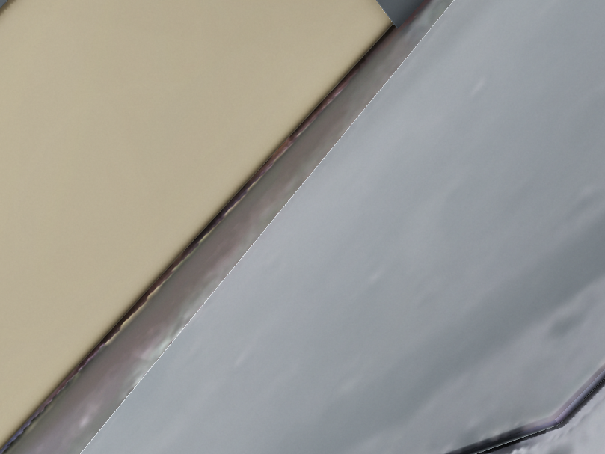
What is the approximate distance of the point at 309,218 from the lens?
536 millimetres

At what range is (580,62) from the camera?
1.611 ft

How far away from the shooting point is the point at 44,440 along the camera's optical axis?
1.836 feet

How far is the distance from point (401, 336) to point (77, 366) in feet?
0.475

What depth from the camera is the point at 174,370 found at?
0.526m

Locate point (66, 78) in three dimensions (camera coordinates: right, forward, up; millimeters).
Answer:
(-54, 570, 34)

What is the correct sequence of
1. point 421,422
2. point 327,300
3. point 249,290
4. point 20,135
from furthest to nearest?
point 20,135 → point 249,290 → point 327,300 → point 421,422

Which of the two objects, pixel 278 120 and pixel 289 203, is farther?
pixel 278 120

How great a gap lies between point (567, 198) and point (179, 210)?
155 mm

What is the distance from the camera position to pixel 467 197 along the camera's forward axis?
1.580ft

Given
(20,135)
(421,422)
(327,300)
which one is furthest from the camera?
(20,135)

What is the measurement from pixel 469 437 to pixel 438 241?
0.249ft

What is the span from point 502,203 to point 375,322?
3.3cm

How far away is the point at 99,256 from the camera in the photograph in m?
0.576

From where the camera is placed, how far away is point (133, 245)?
22.80 inches

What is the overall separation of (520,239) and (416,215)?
0.047 m

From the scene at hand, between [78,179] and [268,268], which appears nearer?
[268,268]

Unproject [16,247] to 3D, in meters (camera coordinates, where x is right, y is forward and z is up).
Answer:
(-0.065, 0.569, -0.005)

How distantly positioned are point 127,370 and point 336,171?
0.064 meters

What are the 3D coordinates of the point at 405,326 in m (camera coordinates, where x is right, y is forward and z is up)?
(0.019, 0.457, -0.018)

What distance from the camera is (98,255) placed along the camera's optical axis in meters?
0.576

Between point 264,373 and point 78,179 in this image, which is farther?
point 78,179

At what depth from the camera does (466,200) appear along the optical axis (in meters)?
0.481
